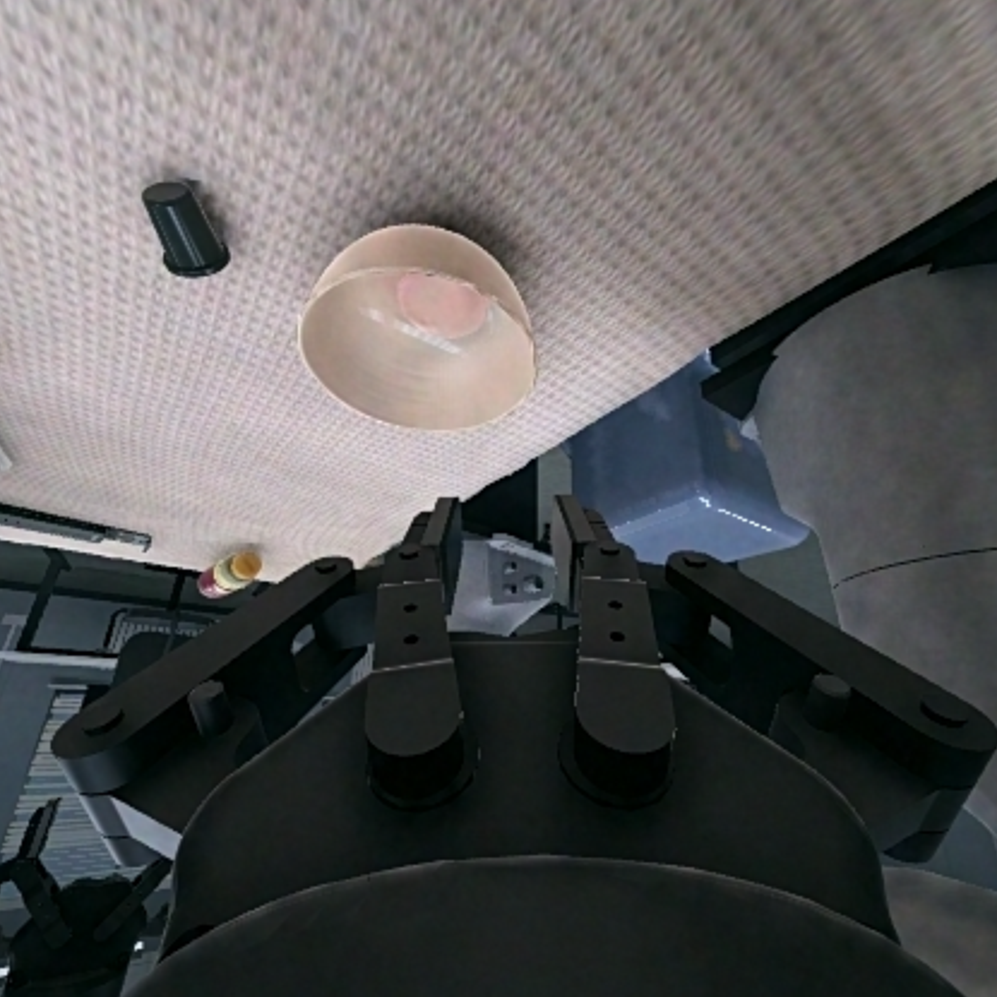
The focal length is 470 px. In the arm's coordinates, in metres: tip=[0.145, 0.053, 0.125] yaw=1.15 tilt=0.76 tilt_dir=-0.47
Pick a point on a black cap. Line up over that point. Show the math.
Black cap: at (186, 236)
Spot straight below the gripper: (516, 195)
Error right in the image ~ -0.147 m
Error up in the image ~ -0.002 m
Image right, in the arm's axes = (cos(yaw), sin(yaw)) = (cos(1.15), sin(1.15)) = (0.408, 0.913)
Image up, in the arm's axes = (-sin(yaw), cos(yaw)) = (-0.913, 0.408)
Move = error right * image right + error up * image up = -0.147 * (0.408, 0.913) + (-0.002) * (-0.913, 0.408) = (-0.058, -0.135) m
New position = tip + move = (0.145, 0.053) + (-0.058, -0.135) = (0.087, -0.082) m
Length of the move = sqrt((-0.058)**2 + (-0.135)**2) = 0.147 m
Lined up before moving (within 0.02 m)? 0.147 >= 0.02, so no
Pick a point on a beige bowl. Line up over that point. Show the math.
Beige bowl: at (486, 366)
Spot straight below the gripper: (516, 195)
Error right in the image ~ -0.016 m
Error up in the image ~ -0.082 m
Image right, in the arm's axes = (cos(yaw), sin(yaw)) = (cos(1.15), sin(1.15)) = (0.408, 0.913)
Image up, in the arm's axes = (-sin(yaw), cos(yaw)) = (-0.913, 0.408)
Move = error right * image right + error up * image up = -0.016 * (0.408, 0.913) + (-0.082) * (-0.913, 0.408) = (0.068, -0.048) m
New position = tip + move = (0.145, 0.053) + (0.068, -0.048) = (0.213, 0.005) m
Length of the move = sqrt(0.068**2 + (-0.048)**2) = 0.083 m
Lined up before moving (within 0.02 m)? 0.083 >= 0.02, so no
